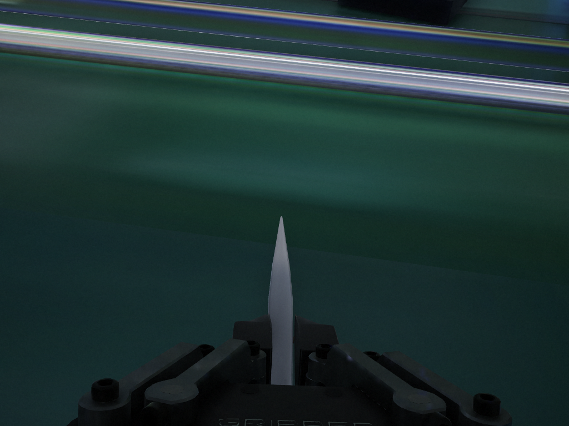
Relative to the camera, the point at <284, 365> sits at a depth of 0.209 m.
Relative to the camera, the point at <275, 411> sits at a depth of 0.123 m.
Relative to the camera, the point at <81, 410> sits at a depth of 0.108 m.
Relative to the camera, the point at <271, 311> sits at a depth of 0.228 m.
